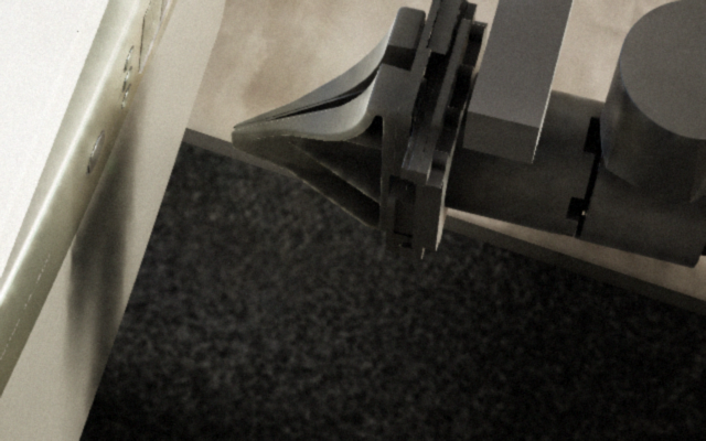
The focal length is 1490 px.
- How far does pixel (x=281, y=398) lie from the point of view of this shot?
- 144 cm
- How much distance separates the camera from pixel (x=698, y=228)?
- 57 cm
- In this picture, how far from the camera is pixel (x=472, y=323)?
- 151 cm
- 300 cm — is pixel (x=292, y=199) closer than that to the camera? (Y/N)
- Y
